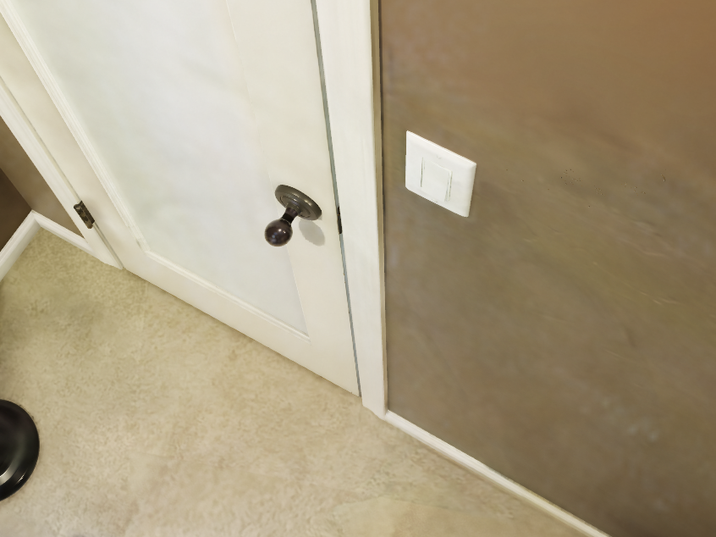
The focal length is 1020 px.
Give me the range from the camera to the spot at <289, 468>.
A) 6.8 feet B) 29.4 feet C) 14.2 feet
A) 6.8 feet
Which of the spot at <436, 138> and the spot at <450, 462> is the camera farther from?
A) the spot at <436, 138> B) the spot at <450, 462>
B) the spot at <450, 462>
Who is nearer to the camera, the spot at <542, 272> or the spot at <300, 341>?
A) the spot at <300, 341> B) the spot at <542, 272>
B) the spot at <542, 272>
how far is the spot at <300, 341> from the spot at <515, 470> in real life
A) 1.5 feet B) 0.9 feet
A) 1.5 feet
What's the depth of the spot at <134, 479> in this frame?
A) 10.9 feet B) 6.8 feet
B) 6.8 feet
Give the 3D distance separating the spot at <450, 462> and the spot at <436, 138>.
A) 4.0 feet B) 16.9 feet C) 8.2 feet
A) 4.0 feet
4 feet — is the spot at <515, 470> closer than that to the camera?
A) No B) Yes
A) No
